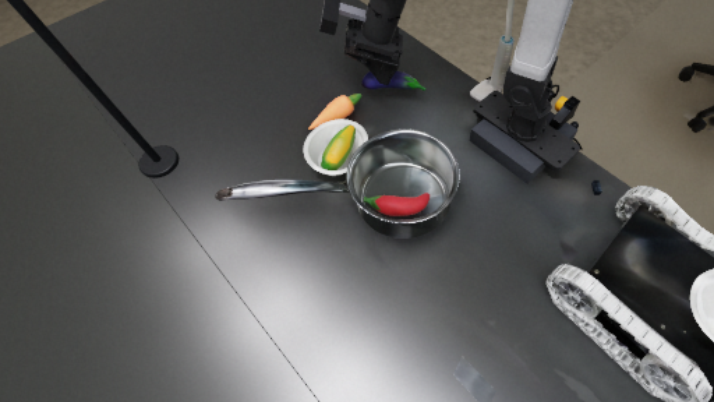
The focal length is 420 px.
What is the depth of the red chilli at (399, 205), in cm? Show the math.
True size: about 9.5 cm
Endpoints: (372, 207), (428, 203)
Size in the image = sqrt((428 - 372)^2 + (207 - 203)^2) = 56 px
Distance from the camera = focal length * true size / size in the image = 420 * 9.5 / 56 = 71.2 cm
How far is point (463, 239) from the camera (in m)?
0.706
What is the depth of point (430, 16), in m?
2.170
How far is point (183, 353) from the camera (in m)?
0.616
